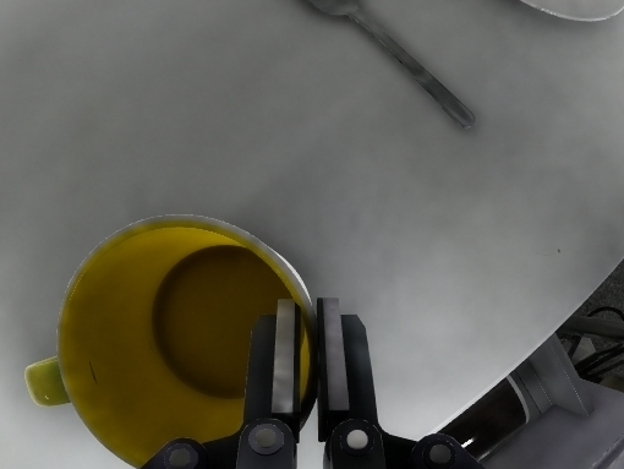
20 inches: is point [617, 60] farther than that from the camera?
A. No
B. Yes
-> A
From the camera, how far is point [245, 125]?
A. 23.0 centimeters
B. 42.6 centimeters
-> A
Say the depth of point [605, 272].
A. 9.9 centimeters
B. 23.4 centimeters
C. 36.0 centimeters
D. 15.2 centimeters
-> B
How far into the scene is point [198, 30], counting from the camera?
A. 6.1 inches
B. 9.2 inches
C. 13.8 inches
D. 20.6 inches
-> B
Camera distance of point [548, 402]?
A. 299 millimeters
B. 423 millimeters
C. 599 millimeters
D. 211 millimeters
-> B
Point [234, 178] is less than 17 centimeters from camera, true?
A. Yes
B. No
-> B
